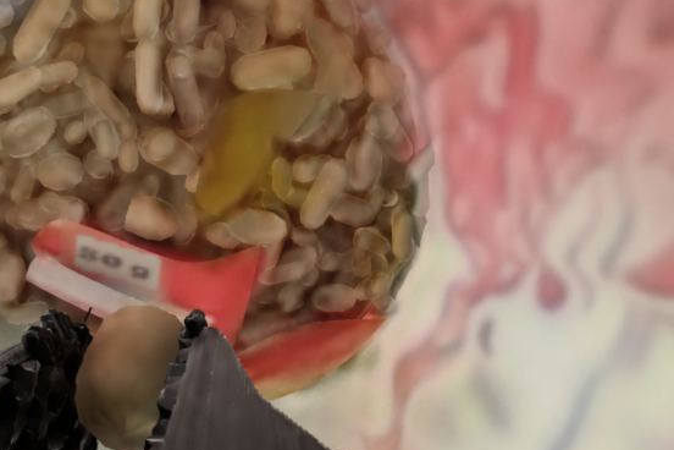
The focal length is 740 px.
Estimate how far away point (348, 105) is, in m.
0.271
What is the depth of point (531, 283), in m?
0.203
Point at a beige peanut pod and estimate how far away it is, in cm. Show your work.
Position in the image: (160, 213)
Endpoints: (127, 212), (179, 225)
Size in the image = √((179 − 127)² + (225 − 212)²) = 54 px
Actual size ≈ 1.8 cm
Distance from the camera = focal length × actual size ÷ size in the image = 740 × 1.8 ÷ 54 = 24.7 cm
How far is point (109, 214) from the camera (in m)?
0.263
